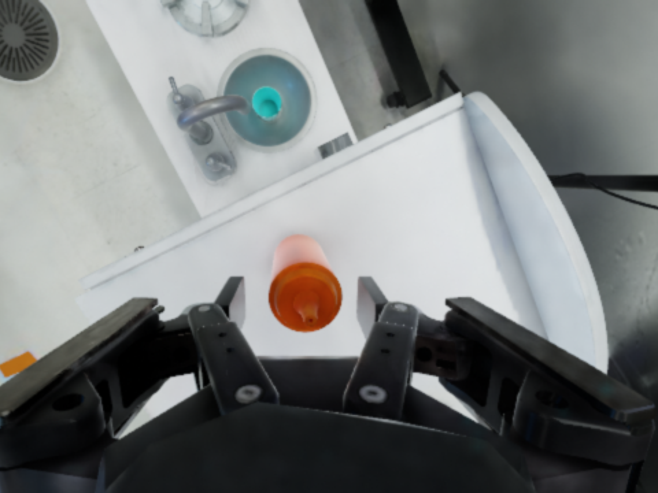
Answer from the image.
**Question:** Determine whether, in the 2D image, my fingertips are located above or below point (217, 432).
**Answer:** above

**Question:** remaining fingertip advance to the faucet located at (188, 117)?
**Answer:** approximately 30.1 centimetres

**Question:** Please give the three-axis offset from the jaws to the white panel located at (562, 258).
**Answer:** 15.7 centimetres right, 0.7 centimetres up, 3.8 centimetres forward

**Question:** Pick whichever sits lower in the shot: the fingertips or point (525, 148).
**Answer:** the fingertips

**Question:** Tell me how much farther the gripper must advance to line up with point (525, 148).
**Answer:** approximately 5.2 centimetres

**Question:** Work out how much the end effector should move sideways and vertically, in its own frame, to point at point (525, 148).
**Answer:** 13.3 centimetres right, 7.0 centimetres up

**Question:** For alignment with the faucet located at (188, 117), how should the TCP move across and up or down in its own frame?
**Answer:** 13.6 centimetres left, 11.4 centimetres up

